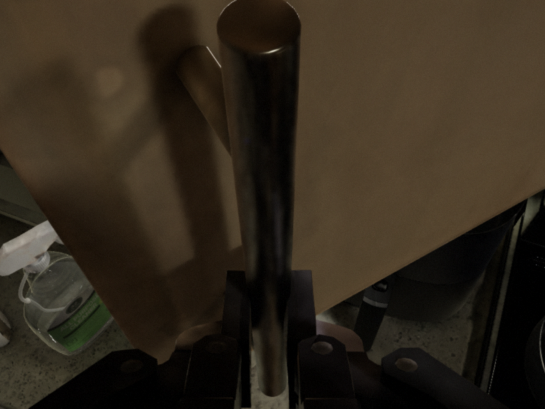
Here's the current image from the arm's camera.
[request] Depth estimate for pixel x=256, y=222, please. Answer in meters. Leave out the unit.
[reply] 0.13
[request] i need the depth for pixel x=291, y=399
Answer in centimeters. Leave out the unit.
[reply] 16
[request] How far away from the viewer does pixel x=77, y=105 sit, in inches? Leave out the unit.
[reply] 5
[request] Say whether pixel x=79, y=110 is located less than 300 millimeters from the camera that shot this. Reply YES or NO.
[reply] YES.
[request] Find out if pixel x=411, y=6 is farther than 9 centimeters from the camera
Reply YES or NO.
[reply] YES.
